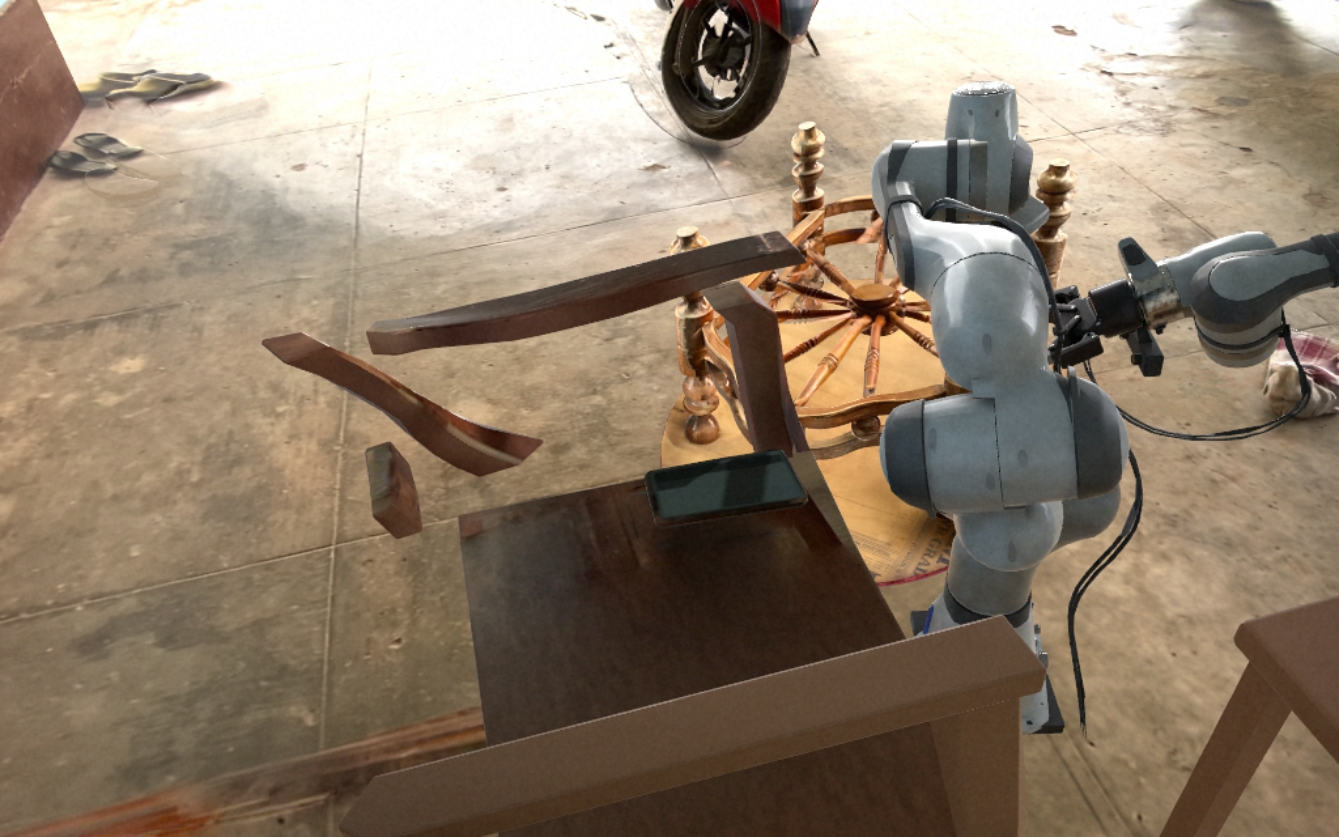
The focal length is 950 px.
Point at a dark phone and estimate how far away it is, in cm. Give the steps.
Location: (759, 491)
Edge pixels: (650, 500), (797, 476)
Apparent span = sqrt((797 - 650)**2 + (500 - 476)**2) = 149 px
True span ~ 17.0 cm
Distance = focal length * true span / apparent span = 950 * 17.0 / 149 = 108.4 cm
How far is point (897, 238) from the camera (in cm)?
101.7
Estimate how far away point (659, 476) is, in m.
1.10
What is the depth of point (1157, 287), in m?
1.29
